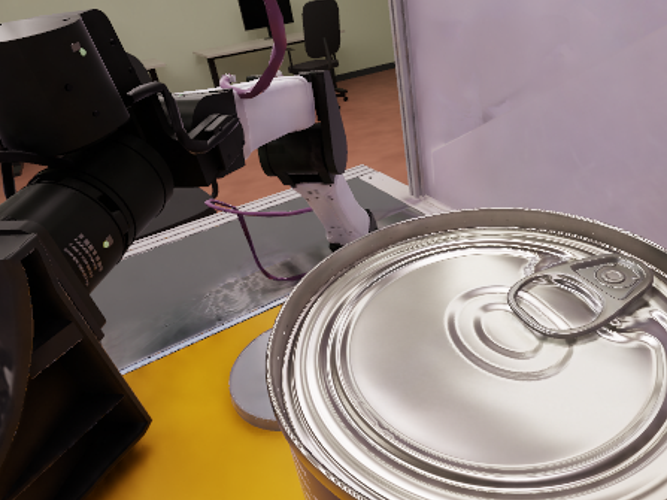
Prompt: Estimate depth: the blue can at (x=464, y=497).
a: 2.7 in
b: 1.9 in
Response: a

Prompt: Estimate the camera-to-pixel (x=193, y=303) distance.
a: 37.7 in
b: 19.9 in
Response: a

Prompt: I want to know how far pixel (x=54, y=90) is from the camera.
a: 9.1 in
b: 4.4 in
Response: a

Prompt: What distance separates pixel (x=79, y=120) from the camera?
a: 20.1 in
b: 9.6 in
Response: b

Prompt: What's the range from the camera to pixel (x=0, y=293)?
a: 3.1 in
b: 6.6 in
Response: b

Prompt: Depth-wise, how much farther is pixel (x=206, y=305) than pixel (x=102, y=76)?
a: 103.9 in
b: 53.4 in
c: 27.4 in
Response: c

